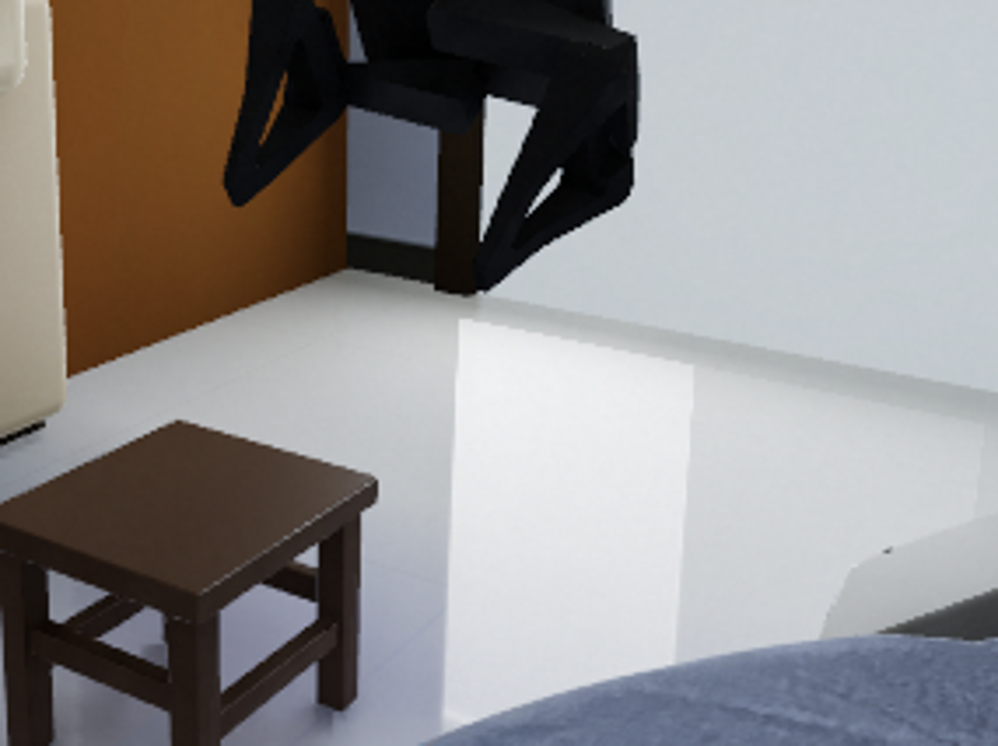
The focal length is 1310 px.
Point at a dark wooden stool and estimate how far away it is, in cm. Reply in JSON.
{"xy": [236, 520], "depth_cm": 142.4}
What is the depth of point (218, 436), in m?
1.647
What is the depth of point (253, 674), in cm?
143.7
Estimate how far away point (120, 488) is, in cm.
149.5
